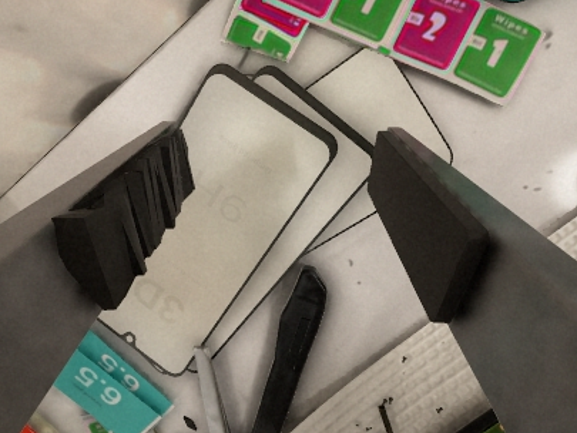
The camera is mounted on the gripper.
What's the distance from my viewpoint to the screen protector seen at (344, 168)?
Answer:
about 13.2 cm
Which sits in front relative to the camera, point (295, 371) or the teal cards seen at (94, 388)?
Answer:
point (295, 371)
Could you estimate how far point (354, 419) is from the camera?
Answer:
about 15.9 cm
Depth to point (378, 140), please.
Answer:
about 7.8 cm
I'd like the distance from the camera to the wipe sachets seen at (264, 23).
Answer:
about 12.9 cm
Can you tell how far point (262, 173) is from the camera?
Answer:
about 13.6 cm
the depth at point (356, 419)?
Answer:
about 15.9 cm
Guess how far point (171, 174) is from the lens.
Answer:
about 6.9 cm
